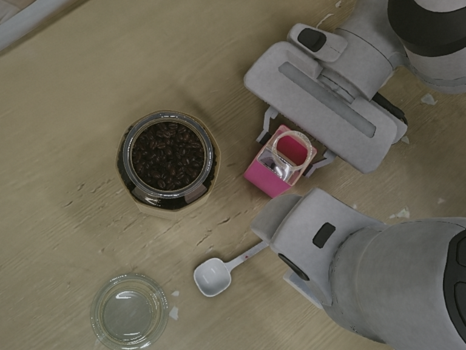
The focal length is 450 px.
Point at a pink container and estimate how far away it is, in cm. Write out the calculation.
Pixel: (296, 147)
Endpoints: (262, 147), (300, 175)
Size in the image = √((300 - 262)² + (175 - 147)²) = 47 px
Real size ≈ 5.6 cm
Distance from the camera = focal length · real size / size in the image = 450 · 5.6 / 47 = 53.6 cm
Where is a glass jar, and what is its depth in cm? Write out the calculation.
Pixel: (137, 177)
Endpoints: (125, 189), (212, 135)
Size in the image = √((212 - 125)² + (189 - 135)²) = 102 px
Real size ≈ 11.2 cm
Distance from the camera = focal length · real size / size in the image = 450 · 11.2 / 102 = 49.4 cm
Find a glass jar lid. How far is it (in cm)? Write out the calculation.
Pixel: (119, 307)
Endpoints: (89, 311), (169, 311)
Size in the image = 169 - 89 = 80 px
Real size ≈ 9.7 cm
Distance from the camera = focal length · real size / size in the image = 450 · 9.7 / 80 = 54.6 cm
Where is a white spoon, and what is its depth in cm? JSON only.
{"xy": [205, 275], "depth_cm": 59.3}
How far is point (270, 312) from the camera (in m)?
0.597
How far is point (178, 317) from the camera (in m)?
0.581
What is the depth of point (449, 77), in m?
0.477
